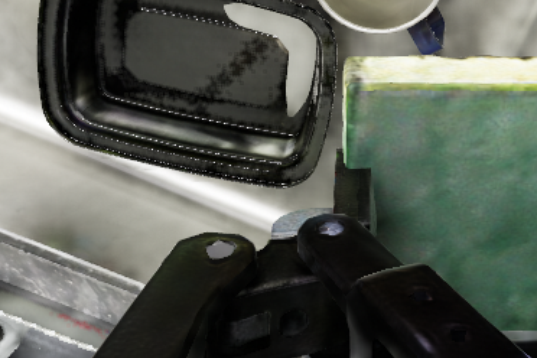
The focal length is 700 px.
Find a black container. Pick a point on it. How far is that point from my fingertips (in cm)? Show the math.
Where the fingertips would meet: at (492, 175), depth ≈ 17.3 cm
Black container: at (127, 94), depth ≈ 59.9 cm
Forward = object depth − fingertip depth = 59.9 − 17.3 = 42.6 cm
Right of the fingertips ≈ -23.7 cm
Down from the fingertips ≈ -4.1 cm
Total distance = √(forward² + right² + down²) = √(42.6² + (-23.7)² + (-4.1)²) = 48.9 cm
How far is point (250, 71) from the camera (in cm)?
57.9
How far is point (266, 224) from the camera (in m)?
0.623
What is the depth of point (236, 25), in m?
0.566
